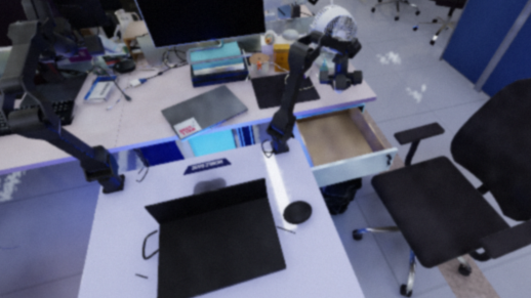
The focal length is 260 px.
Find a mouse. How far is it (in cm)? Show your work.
Position in the image: (302, 212)
Edges: (282, 212), (311, 212)
Size in the image = 311 - 282 = 29 px
True size ≈ 9.2 cm
Depth = focal length × true size / size in the image = 260 × 9.2 / 29 = 82.5 cm
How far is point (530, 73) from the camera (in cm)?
206.0
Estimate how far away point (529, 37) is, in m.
2.01
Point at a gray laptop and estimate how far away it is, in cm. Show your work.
Position in the image: (228, 107)
Edges: (171, 126), (235, 96)
Size in the image = √((235 - 171)² + (126 - 96)²) = 71 px
True size ≈ 31.5 cm
Depth = focal length × true size / size in the image = 260 × 31.5 / 71 = 115.4 cm
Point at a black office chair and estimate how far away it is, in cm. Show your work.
Position in the image: (529, 142)
Edges: (460, 129), (518, 249)
Size in the image = √((518 - 460)² + (249 - 129)²) = 133 px
True size ≈ 57.1 cm
Depth = focal length × true size / size in the image = 260 × 57.1 / 133 = 111.6 cm
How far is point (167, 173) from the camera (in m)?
0.98
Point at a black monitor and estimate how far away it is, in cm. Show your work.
Position in the image: (169, 18)
Edges: (143, 19), (264, 9)
Size in the image = √((264 - 143)² + (19 - 9)²) = 121 px
True size ≈ 52.5 cm
Depth = focal length × true size / size in the image = 260 × 52.5 / 121 = 112.8 cm
